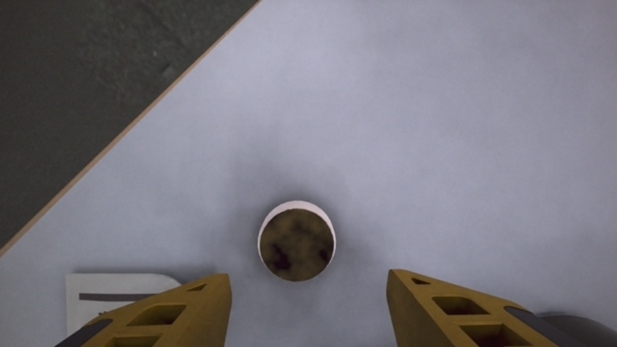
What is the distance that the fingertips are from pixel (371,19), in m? about 0.121 m
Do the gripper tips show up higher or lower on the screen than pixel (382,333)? higher
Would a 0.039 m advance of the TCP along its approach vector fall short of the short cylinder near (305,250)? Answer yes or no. no
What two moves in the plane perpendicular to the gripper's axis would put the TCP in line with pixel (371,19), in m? 0.032 m right, then 0.095 m up
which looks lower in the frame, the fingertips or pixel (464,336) pixel (464,336)
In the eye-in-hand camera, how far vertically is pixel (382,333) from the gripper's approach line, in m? 0.053 m down
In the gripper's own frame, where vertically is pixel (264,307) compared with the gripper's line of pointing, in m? 0.038 m down
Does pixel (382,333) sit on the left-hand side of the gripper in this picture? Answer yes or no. no
